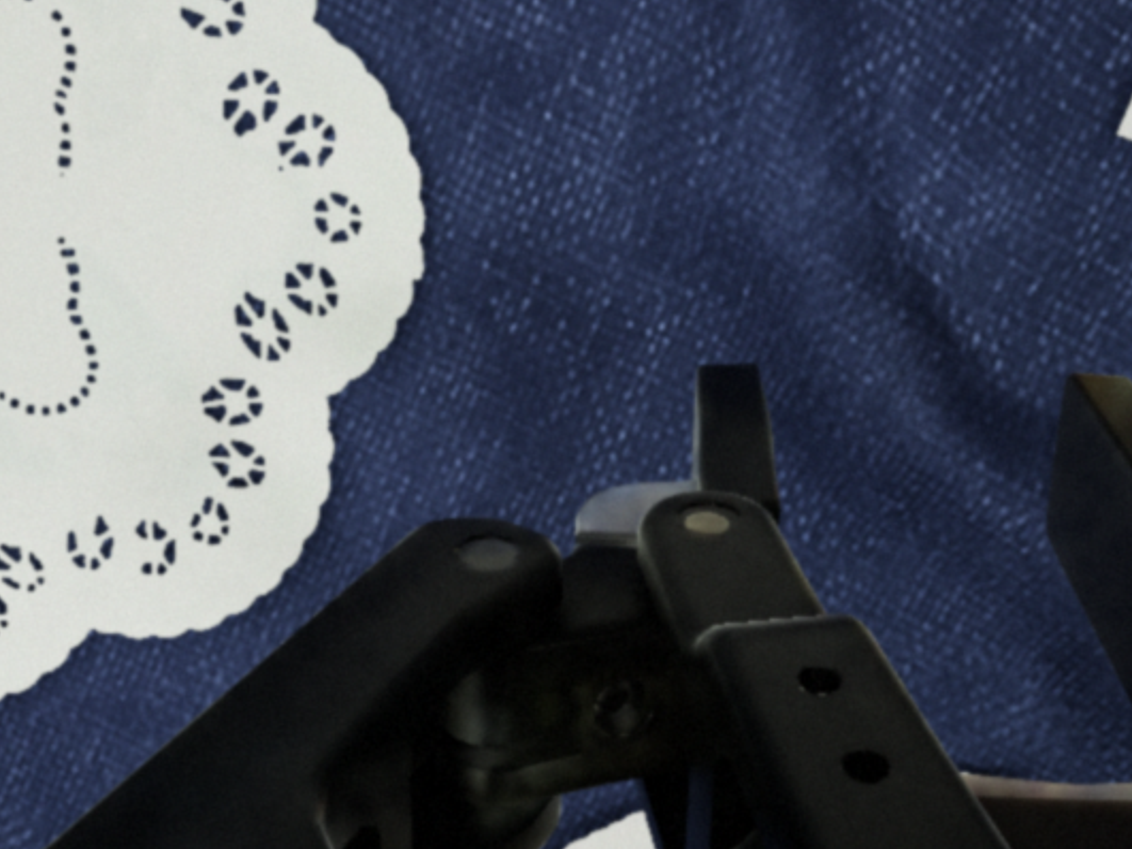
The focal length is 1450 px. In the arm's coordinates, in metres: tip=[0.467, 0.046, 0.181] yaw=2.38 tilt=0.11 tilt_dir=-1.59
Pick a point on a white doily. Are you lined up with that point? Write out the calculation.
White doily: pixel (152, 225)
Spot straight below the gripper: (846, 206)
Offset right in the picture ~ -0.158 m
Offset up in the picture ~ -0.013 m
Picture right, in the arm's axes = (cos(yaw), sin(yaw)) = (cos(2.38), sin(2.38)) = (-0.724, 0.690)
Picture up, in the arm's axes = (-sin(yaw), cos(yaw)) = (-0.690, -0.724)
Move = offset right * picture right + offset up * picture up = -0.158 * (-0.724, 0.690) + (-0.013) * (-0.690, -0.724) = (0.123, -0.100) m
New position = tip + move = (0.467, 0.046) + (0.123, -0.100) = (0.590, -0.054) m
Distance to move = sqrt(0.123**2 + (-0.100)**2) = 0.159 m
Lined up (within 0.02 m)? 0.159 >= 0.02, so no
